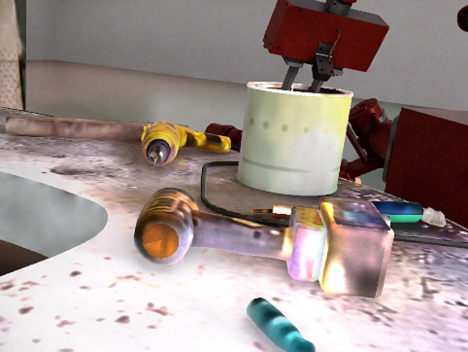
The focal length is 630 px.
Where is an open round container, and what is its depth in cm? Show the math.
Pixel: (312, 126)
Endpoints: (241, 133), (343, 144)
Apparent size = sqrt((343 - 241)^2 + (144 - 133)^2) = 103 px
Real size ≈ 15.5 cm
Depth = focal length * real size / apparent size = 630 * 15.5 / 103 = 94.8 cm
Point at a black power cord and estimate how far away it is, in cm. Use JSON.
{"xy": [205, 203], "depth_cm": 84.6}
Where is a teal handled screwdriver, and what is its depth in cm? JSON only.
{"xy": [255, 311], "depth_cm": 50.5}
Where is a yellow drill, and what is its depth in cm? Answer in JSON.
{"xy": [157, 151], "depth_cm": 98.9}
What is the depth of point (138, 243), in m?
0.61
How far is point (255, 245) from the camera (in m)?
0.61
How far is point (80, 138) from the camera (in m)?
1.26
